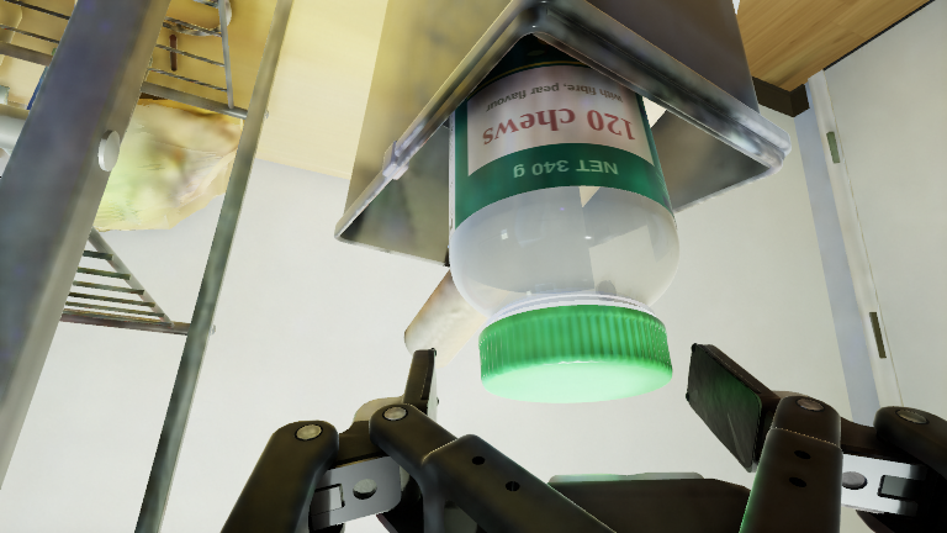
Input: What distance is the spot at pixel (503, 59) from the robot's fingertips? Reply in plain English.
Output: The distance from the fingertips to the spot at pixel (503, 59) is 4.4 inches.
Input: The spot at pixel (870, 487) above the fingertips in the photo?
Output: No.
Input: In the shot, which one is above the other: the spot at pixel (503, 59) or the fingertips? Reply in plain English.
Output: In the shot, the spot at pixel (503, 59) is above the fingertips.
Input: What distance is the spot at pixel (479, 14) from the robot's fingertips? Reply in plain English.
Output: The distance from the fingertips to the spot at pixel (479, 14) is 5.3 inches.
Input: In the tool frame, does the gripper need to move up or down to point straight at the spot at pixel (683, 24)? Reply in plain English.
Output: For pointing at the spot at pixel (683, 24), the required vertical shift in gripper coordinates is up.
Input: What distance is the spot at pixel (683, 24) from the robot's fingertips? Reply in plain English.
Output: The distance from the fingertips to the spot at pixel (683, 24) is 5.9 inches.
